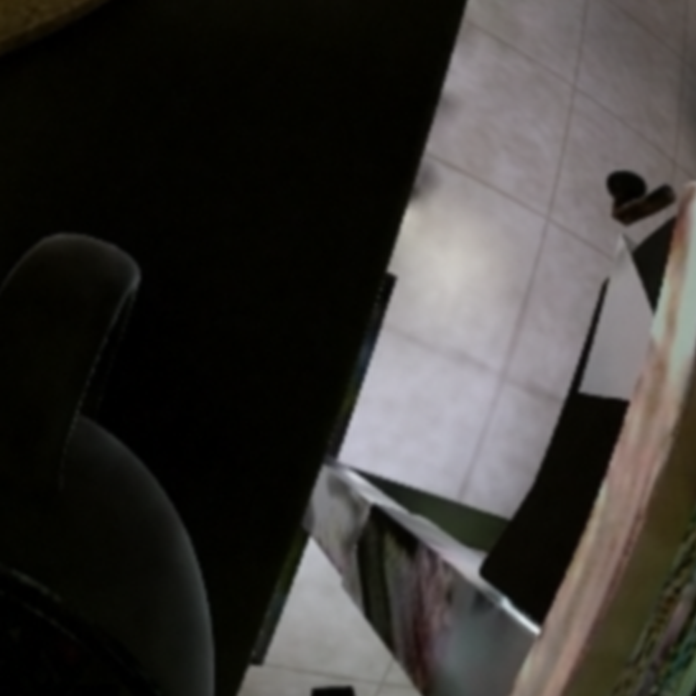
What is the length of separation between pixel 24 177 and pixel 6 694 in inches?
5.43

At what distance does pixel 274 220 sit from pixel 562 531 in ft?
0.817

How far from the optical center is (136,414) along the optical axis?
16.5 centimetres

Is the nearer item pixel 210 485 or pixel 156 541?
pixel 156 541

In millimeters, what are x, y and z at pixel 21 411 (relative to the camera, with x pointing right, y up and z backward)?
(-44, -7, -72)

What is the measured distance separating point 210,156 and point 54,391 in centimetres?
11.4

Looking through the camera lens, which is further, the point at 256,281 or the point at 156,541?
the point at 256,281

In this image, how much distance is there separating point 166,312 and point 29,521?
0.105 m

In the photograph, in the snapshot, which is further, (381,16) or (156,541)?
(381,16)

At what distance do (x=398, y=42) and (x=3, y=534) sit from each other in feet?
0.617

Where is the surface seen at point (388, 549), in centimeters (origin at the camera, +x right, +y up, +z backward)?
(3.7, -16.6, -47.8)

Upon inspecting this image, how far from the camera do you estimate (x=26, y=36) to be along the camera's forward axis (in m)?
0.144

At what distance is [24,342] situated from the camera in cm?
7.3

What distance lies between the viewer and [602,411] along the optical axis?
0.331m

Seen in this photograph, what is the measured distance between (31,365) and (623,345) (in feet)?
1.093

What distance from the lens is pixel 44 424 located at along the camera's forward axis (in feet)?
0.241

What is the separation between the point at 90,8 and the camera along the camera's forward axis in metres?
0.152

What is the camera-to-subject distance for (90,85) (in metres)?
0.157

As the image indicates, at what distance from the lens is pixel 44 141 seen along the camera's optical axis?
0.153 metres

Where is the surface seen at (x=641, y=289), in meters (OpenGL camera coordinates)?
(0.177, 0.041, -0.334)

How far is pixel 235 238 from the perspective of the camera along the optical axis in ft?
0.565
